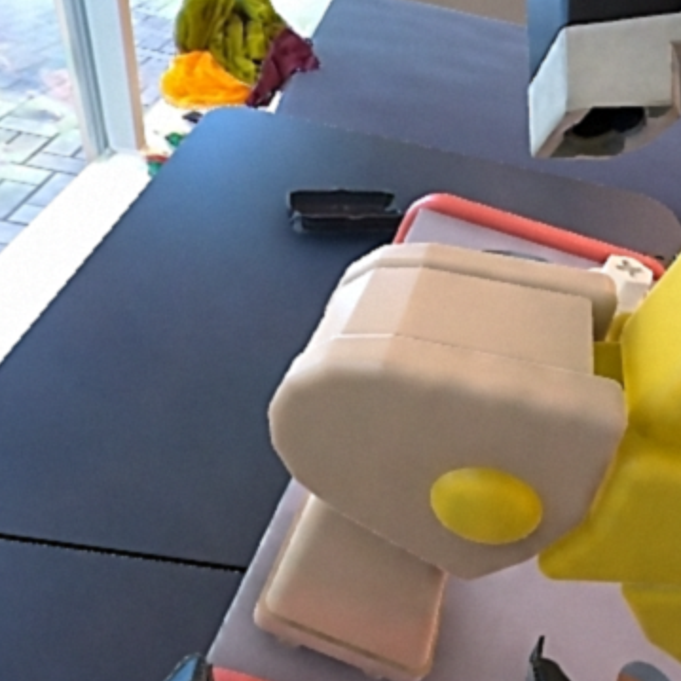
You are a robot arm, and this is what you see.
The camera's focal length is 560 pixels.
Operator: Range to the maroon cloth @ x=270, y=80? Give it in meters.
Robot: 1.636
Operator: Range to the black case @ x=334, y=202? Give it in meters.
Robot: 0.559
Operator: Range to the green cloth @ x=230, y=29? Give it in meters.
Robot: 1.631
Operator: Range to point x=213, y=78? Give it in meters.
Robot: 1.598
Operator: Range to point x=97, y=634? Give it in meters.
Robot: 0.256
Operator: Range to point x=363, y=564? Give it in meters.
Robot: 0.094
